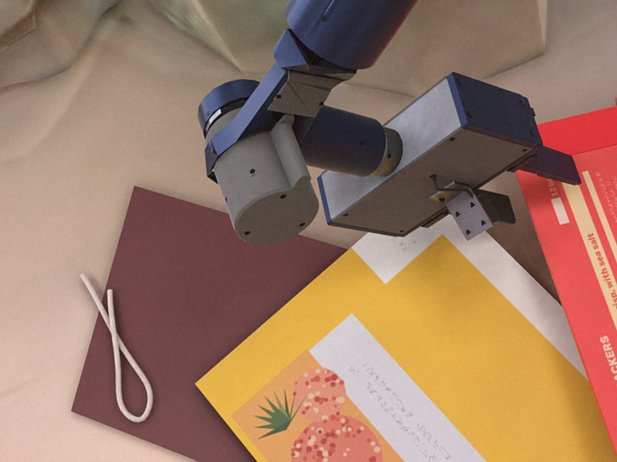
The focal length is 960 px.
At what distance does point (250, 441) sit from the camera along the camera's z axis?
85.4 cm

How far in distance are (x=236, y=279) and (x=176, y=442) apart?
162 millimetres

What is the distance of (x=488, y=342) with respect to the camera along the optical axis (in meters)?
0.846

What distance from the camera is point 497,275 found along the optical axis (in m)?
0.863

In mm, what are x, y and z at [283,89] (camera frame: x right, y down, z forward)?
(-14, -82, 555)

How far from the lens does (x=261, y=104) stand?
1.851ft

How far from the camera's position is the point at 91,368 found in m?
0.932

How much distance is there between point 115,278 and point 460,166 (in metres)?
0.404

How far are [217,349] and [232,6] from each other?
32.2 cm

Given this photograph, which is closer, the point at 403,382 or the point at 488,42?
the point at 403,382

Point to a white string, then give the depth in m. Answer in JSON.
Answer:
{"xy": [118, 340], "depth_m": 0.929}

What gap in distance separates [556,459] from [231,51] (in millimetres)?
504

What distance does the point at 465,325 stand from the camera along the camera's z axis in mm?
854

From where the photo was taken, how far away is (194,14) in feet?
3.173

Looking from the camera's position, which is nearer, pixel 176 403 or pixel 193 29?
pixel 176 403

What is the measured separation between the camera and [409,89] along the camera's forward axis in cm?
96.0

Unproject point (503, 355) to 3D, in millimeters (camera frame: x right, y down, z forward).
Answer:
(170, 109, 840)

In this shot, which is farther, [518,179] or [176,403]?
[176,403]
